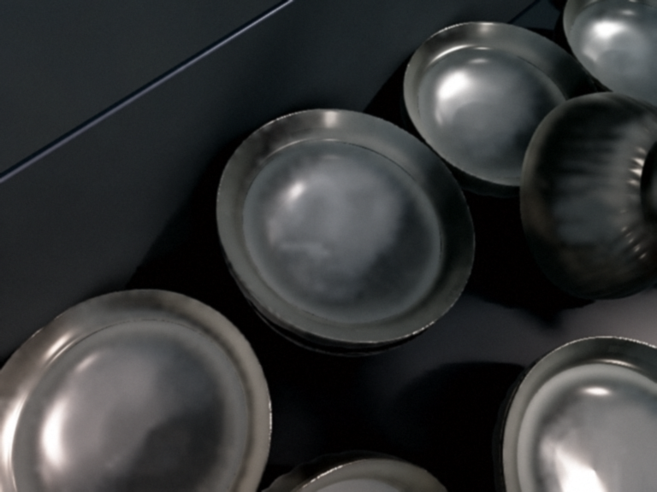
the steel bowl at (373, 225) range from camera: 23.8cm
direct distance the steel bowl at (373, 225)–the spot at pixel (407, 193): 2.4cm
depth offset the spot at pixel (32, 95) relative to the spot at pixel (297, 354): -12.8cm
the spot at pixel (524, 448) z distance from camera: 21.5cm
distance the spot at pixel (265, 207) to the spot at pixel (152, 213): 5.1cm
